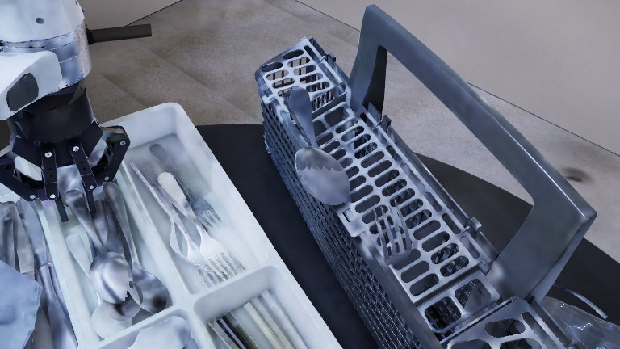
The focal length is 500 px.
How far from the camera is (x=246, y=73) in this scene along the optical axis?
195.7cm

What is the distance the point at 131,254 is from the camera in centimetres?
53.2

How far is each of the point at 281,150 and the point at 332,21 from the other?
176.9 centimetres

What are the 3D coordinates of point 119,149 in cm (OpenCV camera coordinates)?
(-20.3, -2.6, 53.5)

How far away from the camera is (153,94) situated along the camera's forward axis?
1.86 meters

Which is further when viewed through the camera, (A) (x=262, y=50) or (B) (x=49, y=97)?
(A) (x=262, y=50)

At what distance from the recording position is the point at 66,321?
1.583 feet

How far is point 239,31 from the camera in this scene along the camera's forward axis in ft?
7.06

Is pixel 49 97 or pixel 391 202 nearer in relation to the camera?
pixel 49 97

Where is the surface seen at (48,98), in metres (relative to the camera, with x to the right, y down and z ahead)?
(-0.231, -0.067, 0.443)

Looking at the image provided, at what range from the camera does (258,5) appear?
2305 millimetres

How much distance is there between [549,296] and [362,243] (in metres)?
0.24

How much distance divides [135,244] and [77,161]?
0.11 metres

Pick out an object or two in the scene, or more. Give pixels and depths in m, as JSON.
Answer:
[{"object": "fork", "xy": [209, 250], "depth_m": 0.545}, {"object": "grey dishwasher cutlery basket", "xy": [345, 139], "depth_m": 0.545}, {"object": "metal spoon", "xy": [335, 187], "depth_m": 0.418}]

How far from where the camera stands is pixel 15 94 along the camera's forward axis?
0.39m

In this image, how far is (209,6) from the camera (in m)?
2.28

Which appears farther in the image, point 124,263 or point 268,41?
point 268,41

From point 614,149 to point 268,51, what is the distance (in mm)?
1332
